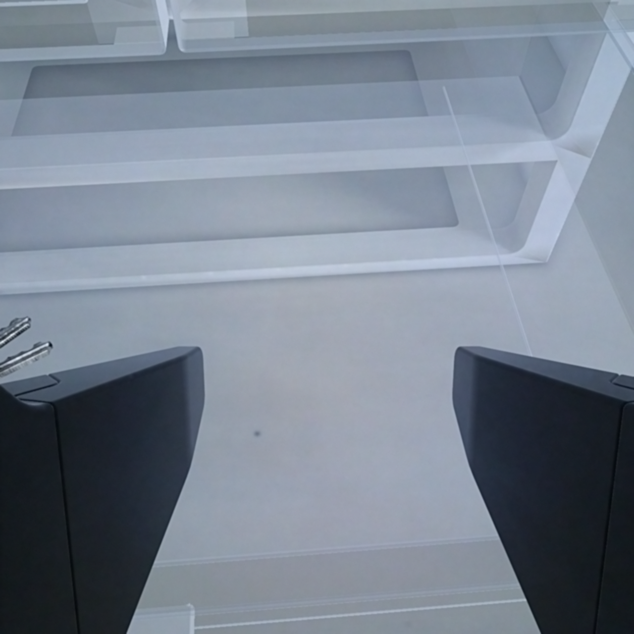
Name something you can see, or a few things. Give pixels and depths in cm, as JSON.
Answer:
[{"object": "keys", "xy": [20, 361], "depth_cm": 20.5}]

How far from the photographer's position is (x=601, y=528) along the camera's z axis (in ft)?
0.211

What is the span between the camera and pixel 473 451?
0.098 metres

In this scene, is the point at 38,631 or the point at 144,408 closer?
the point at 38,631

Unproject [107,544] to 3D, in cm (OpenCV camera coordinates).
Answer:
(-2.3, 2.5, 7.2)

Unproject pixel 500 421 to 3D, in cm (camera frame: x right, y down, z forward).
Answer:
(2.5, 1.4, 8.8)

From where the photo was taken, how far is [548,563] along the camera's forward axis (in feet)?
0.248

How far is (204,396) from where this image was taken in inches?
4.41

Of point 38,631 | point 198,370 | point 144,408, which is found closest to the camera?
point 38,631

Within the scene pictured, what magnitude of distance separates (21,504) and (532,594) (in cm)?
6.0

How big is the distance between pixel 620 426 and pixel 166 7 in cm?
21.3

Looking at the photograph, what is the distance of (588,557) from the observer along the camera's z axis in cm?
6.7

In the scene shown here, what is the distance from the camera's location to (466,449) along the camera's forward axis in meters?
0.102

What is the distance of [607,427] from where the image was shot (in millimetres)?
63

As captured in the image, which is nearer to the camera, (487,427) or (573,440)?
(573,440)

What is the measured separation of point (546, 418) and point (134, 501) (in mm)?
50

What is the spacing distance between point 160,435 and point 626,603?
5.8 cm

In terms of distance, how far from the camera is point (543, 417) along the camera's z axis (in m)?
0.076
